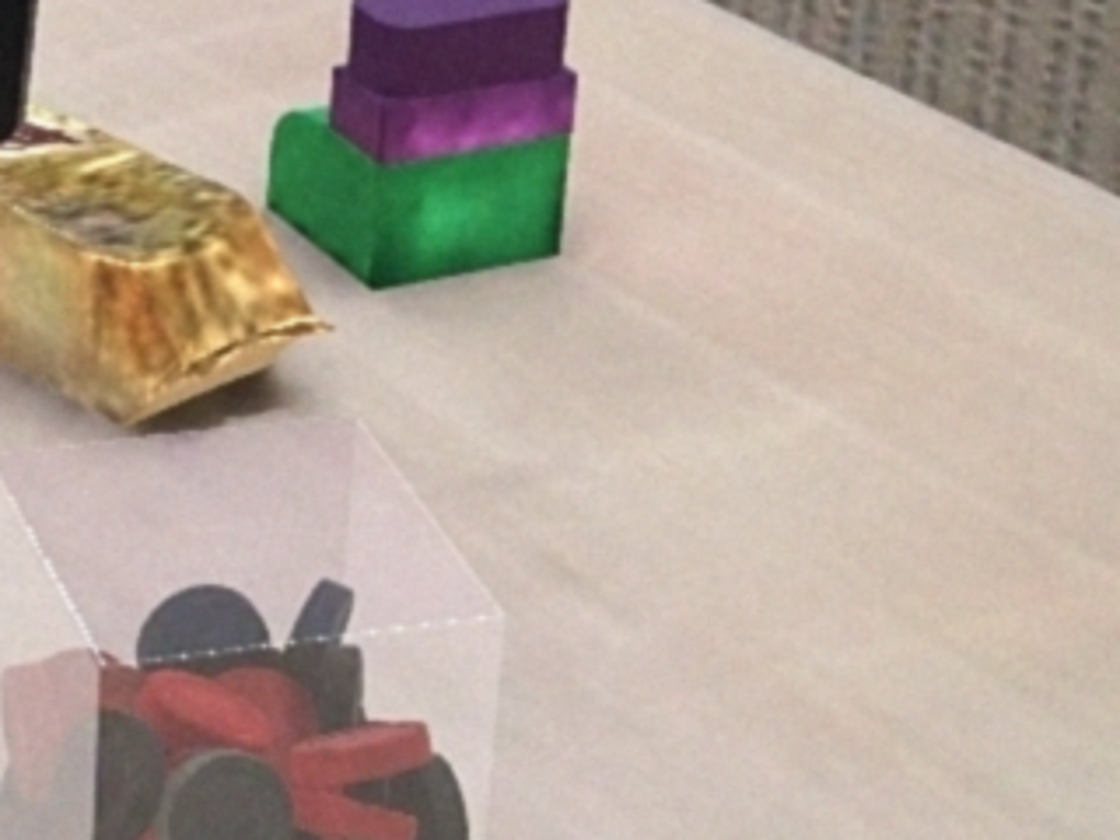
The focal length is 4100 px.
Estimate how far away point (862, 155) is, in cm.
123.8
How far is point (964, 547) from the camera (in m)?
1.016
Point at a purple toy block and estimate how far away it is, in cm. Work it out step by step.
Position in the image: (386, 99)
Endpoints: (332, 84), (566, 48)
Size in pixels = √((566 − 332)² + (84 − 48)²) = 237 px
Physical size ≈ 6.5 cm
Depth = focal length × physical size ÷ size in pixels = 4100 × 6.5 ÷ 237 = 112.4 cm
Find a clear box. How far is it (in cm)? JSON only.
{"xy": [204, 638], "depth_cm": 74.6}
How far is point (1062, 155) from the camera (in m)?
2.075
